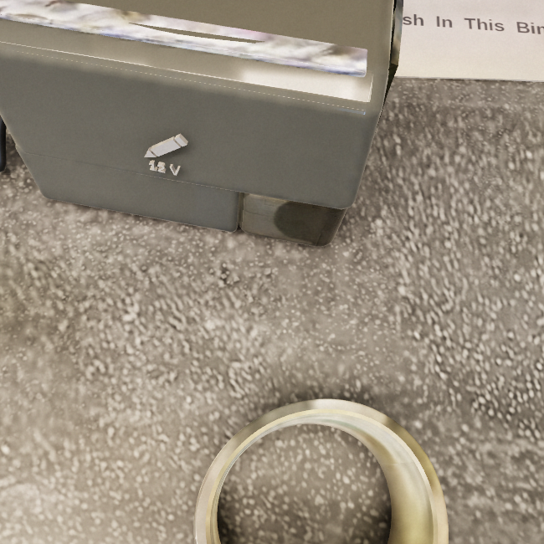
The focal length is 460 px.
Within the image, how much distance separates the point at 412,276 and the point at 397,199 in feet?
0.15

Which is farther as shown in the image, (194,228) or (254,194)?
(194,228)

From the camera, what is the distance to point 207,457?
20.0 cm

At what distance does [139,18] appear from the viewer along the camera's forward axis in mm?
166

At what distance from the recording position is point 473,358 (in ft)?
0.76

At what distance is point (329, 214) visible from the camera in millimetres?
218

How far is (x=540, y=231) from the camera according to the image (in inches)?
10.43

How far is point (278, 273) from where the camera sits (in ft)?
0.79

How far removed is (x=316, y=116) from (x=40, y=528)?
0.653ft

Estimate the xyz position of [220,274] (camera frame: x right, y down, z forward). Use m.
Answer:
(-0.027, 0.002, 0.238)

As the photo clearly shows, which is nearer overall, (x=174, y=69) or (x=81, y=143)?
(x=174, y=69)

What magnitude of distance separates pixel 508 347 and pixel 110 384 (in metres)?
0.19

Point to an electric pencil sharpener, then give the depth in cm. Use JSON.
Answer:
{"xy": [117, 38], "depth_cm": 16.4}

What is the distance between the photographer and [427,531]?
15.7 centimetres

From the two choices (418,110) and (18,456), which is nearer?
(18,456)

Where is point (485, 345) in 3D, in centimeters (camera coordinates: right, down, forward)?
(10.3, 3.7, 23.5)

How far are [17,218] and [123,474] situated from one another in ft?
0.48

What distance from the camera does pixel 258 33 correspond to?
0.546 ft
